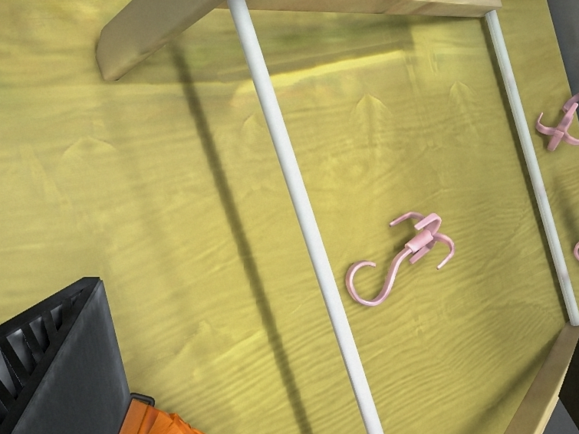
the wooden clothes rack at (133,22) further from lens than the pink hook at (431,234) No
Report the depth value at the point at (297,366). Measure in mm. 436 mm
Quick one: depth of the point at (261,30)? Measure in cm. 45.1 cm
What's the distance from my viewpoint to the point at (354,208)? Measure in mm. 489 mm
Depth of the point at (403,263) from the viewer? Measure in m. 0.516 m
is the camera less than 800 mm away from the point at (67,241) Yes
